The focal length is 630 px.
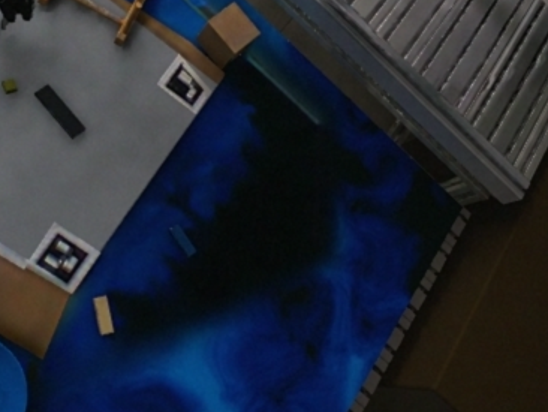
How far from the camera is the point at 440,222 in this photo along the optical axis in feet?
3.629

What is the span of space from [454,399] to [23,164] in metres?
0.720

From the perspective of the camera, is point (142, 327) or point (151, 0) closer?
point (142, 327)

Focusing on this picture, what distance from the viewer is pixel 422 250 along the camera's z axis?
42.37 inches

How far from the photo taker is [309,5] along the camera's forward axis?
0.982 m

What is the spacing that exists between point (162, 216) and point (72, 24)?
0.304 metres

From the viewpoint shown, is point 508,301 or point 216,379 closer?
point 216,379

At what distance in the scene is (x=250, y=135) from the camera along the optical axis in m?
0.979

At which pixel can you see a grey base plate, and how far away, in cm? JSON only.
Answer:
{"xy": [30, 200], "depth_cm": 80.7}

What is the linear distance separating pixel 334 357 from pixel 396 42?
50.0 centimetres

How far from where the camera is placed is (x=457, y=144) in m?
1.043

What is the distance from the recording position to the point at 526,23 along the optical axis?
1.160 metres

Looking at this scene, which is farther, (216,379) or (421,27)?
(421,27)

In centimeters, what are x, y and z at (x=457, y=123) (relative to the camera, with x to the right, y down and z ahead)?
(29.6, -13.4, 104.7)

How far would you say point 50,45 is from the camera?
0.861 meters

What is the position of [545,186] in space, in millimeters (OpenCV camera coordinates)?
(486, -36, 1177)

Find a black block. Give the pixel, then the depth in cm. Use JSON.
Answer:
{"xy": [50, 95], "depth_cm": 83.8}

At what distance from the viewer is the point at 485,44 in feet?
3.621

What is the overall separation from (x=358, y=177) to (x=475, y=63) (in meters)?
0.277
